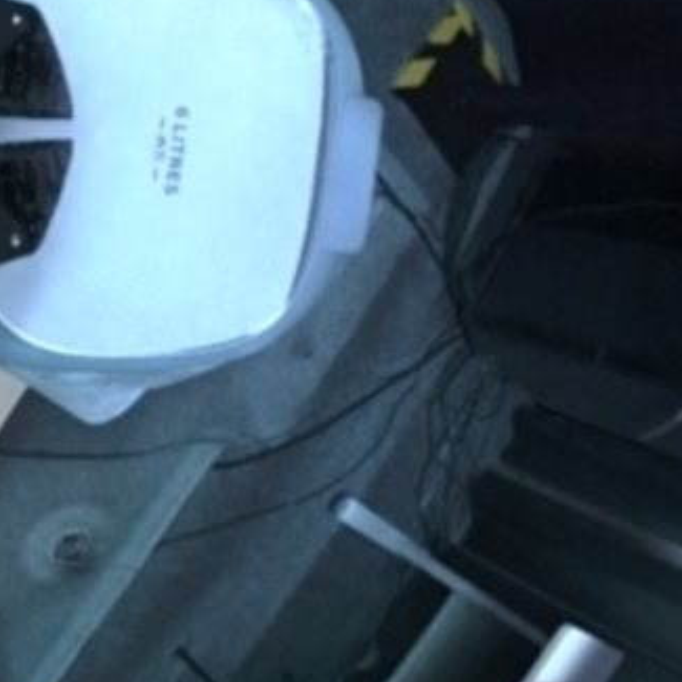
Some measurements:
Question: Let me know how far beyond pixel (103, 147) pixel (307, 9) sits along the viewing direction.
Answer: 38 millimetres.

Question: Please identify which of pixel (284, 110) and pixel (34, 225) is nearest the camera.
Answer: Pixel (34, 225), I think.

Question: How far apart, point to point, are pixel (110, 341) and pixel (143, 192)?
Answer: 59 millimetres or so.

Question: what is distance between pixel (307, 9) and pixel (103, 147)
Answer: ~109 millimetres

